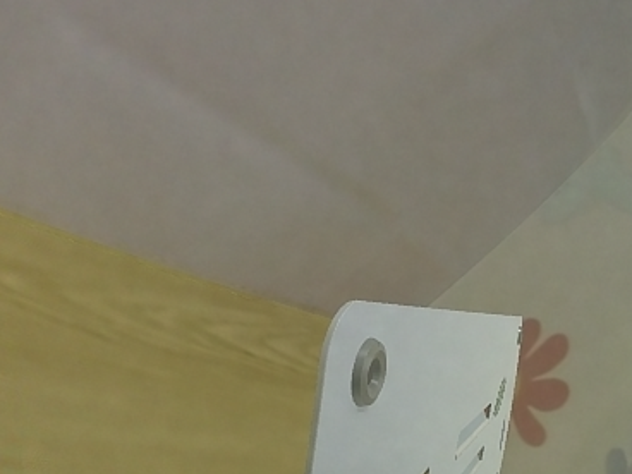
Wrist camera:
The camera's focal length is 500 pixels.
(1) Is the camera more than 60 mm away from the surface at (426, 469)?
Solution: yep
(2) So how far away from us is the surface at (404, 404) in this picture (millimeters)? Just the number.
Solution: 74
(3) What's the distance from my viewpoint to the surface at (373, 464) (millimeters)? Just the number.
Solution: 64
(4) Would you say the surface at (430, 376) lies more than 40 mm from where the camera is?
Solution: yep
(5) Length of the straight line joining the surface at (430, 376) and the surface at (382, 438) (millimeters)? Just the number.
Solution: 22
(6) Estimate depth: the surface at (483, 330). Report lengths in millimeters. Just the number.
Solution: 130
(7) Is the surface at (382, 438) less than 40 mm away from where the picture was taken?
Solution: nope
